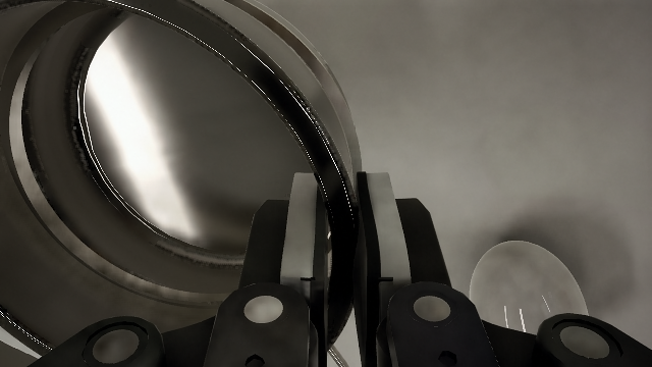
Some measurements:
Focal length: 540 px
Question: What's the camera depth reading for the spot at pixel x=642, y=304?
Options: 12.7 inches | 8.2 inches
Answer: 8.2 inches

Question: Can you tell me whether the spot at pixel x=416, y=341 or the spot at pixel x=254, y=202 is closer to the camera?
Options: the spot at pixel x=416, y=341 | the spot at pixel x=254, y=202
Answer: the spot at pixel x=416, y=341

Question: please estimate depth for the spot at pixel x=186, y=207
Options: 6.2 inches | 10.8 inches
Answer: 6.2 inches

